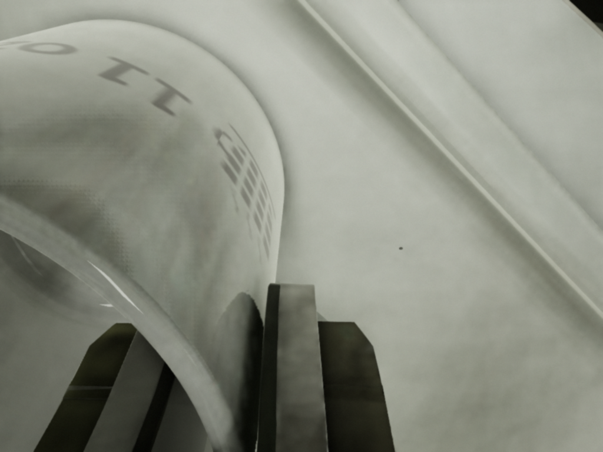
Which is further into the scene, the spot at (589, 231) or the spot at (131, 399)?
spot at (589, 231)
Tell me the distance between the camera and the spot at (243, 344). In m, please. Digits only.
0.069
How far is the spot at (373, 17) from where the picture was taken (m)? Digits only.
0.112
Identify the one closer to the camera: the spot at (189, 241) or the spot at (542, 97).
spot at (189, 241)
I need to know if the spot at (596, 165) is closer than 0.2 m to the camera. Return a boolean.
true
Distance from the spot at (243, 344) to the spot at (189, 241) (m)? Digits only.
0.014
Determine the distance from the spot at (373, 17) to the spot at (596, 165). In m, please. Digits only.
0.083
